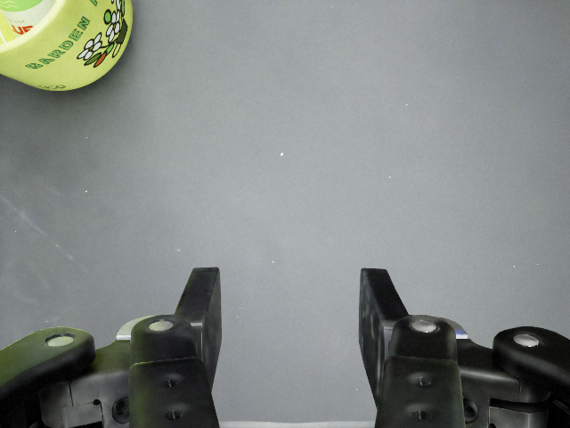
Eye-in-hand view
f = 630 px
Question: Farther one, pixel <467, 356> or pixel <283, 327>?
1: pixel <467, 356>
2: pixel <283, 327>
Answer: 2

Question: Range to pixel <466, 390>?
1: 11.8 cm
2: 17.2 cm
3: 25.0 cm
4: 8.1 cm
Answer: 1

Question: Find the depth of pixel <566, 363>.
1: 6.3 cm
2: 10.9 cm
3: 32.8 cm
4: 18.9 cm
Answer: 2

